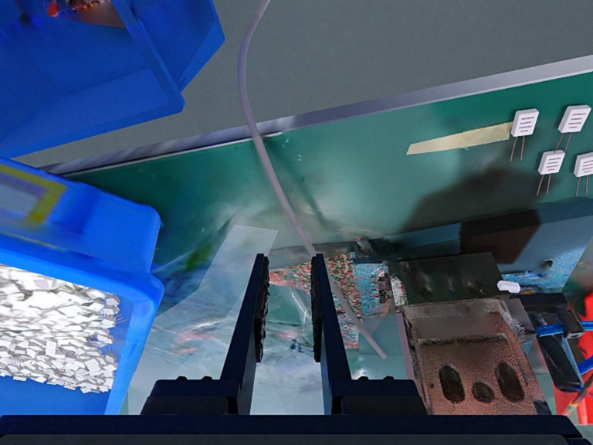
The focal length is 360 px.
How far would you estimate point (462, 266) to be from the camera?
0.257 metres

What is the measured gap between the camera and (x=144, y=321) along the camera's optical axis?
0.745ft

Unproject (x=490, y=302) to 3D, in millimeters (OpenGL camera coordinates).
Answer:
(131, -54, -241)

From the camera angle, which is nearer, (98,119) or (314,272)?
(314,272)

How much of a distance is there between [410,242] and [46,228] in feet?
0.800

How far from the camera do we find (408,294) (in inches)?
9.88

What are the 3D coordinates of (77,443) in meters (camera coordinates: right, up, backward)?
(-0.054, -0.055, -0.088)

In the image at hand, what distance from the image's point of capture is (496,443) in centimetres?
8.8

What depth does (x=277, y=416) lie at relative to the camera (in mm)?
95

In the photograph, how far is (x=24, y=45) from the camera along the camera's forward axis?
68.7cm

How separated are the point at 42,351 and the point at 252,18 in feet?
1.446

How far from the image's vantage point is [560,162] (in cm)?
22.2

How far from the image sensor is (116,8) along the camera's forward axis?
1.430 feet

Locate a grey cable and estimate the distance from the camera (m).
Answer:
[250,26], 0.242 m

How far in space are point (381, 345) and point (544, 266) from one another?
0.173 m

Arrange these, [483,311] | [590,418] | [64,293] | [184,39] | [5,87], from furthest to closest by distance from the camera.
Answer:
[5,87], [184,39], [590,418], [64,293], [483,311]

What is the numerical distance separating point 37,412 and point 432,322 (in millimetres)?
520

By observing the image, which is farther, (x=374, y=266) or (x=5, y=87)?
(x=5, y=87)
